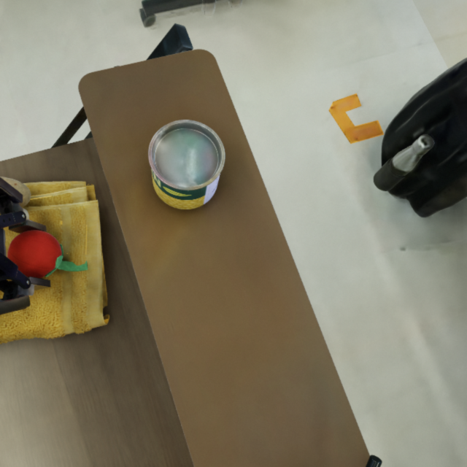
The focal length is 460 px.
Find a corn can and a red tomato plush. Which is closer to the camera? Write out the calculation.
Corn can: pixel (195, 172), depth ≈ 40.3 cm
Red tomato plush: pixel (32, 262), depth ≈ 47.3 cm
Depths: 40.3 < 47.3
Answer: corn can
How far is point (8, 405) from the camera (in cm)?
49.7
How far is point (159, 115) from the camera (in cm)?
46.7
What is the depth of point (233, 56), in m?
1.465
